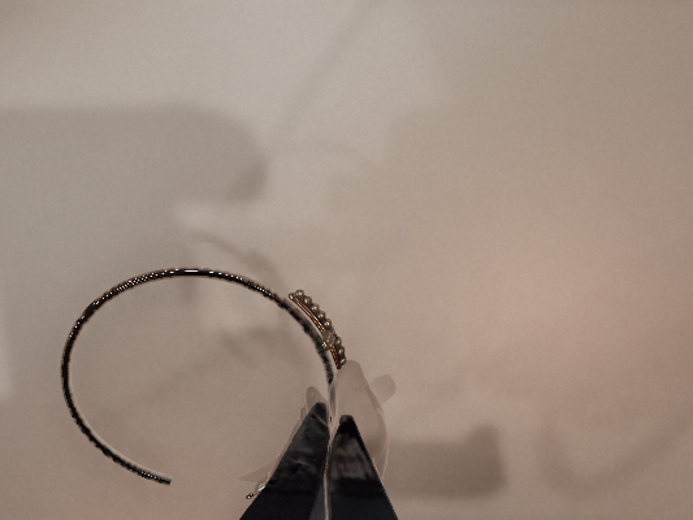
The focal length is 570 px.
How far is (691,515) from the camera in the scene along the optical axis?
0.508 feet

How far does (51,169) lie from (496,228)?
0.396ft

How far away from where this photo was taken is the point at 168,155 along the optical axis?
15.2cm

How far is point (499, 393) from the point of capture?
0.15 meters

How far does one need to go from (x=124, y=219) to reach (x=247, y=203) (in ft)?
0.11

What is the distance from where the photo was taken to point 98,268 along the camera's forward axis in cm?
15.3

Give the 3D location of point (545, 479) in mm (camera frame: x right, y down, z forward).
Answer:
(53, 59, 155)

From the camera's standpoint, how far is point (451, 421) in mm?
154

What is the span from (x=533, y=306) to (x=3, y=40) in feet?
0.52

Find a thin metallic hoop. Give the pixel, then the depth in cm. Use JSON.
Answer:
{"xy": [319, 343], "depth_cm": 10.8}

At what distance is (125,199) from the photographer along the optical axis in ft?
0.50

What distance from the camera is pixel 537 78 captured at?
0.15m

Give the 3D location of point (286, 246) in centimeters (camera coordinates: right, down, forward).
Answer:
(-1.6, -0.4, 15.3)

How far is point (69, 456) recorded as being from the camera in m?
0.15

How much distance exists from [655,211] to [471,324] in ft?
0.18
